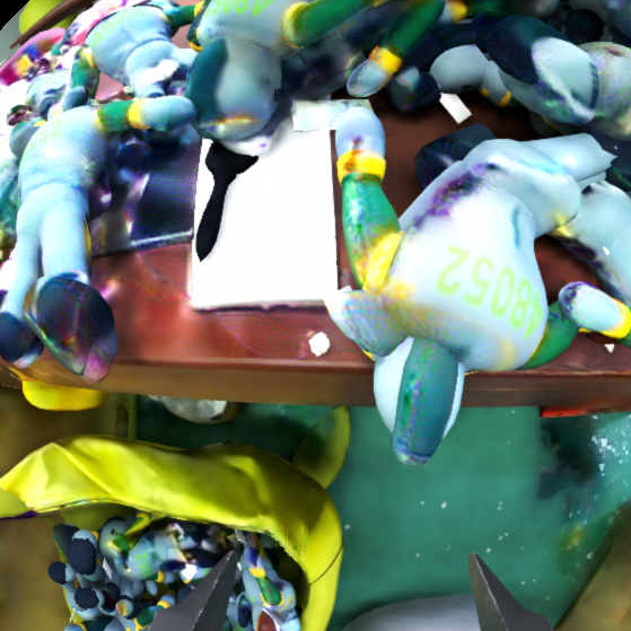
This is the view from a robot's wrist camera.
- Camera view: the black brush left or right of the gripper?
- left
- Camera view: the spot at pixel (x=473, y=274) left or right of the gripper?
- right
- Camera view: the spot at pixel (x=625, y=120) left or right of the gripper?
- right
- Camera view: the spot at pixel (x=601, y=266) left or right of the gripper?
- right
